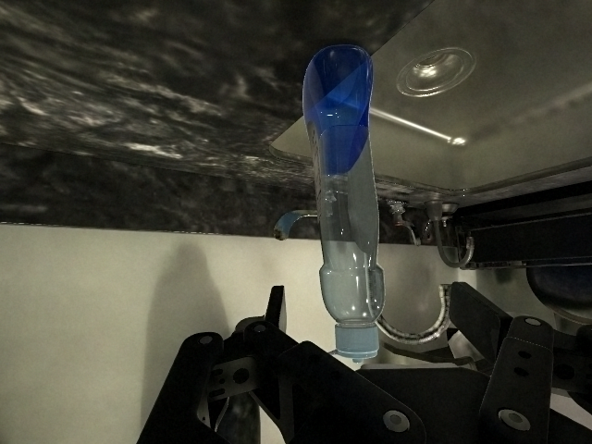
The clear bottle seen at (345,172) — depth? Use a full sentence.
The clear bottle seen at (345,172) is at a depth of 0.201 metres.
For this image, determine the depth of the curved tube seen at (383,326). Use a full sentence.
In camera coordinates, the curved tube seen at (383,326) has a depth of 0.542 metres.
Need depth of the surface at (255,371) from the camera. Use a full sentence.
From where the picture was taken, the surface at (255,371) is about 0.105 metres away.
